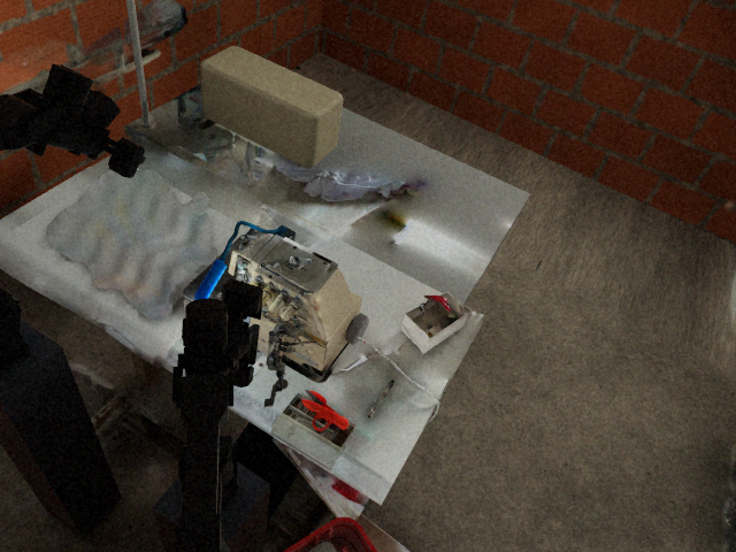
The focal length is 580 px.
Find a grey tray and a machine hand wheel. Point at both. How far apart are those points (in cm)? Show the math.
Grey tray: pixel (300, 429), depth: about 110.0 cm
Machine hand wheel: pixel (359, 329), depth: about 117.2 cm
Offset in the image plane: about 21.4 cm
Depth offset = 117.2 - 110.0 = 7.2 cm
Distance = sqrt(offset in the image plane^2 + depth offset^2) = sqrt(21.4^2 + 7.2^2) = 22.6 cm
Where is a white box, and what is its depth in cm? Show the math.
Location: (442, 323)
Edge pixels: (411, 341), (456, 299)
Size in the image = sqrt((456 - 411)^2 + (341 - 299)^2) = 62 px
Real size: about 14.5 cm
Distance = focal length * real size / size in the image = 580 * 14.5 / 62 = 135.6 cm
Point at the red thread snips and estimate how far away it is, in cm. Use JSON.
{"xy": [320, 406], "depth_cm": 112.0}
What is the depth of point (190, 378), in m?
0.789
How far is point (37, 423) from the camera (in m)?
1.186
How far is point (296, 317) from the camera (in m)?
1.102
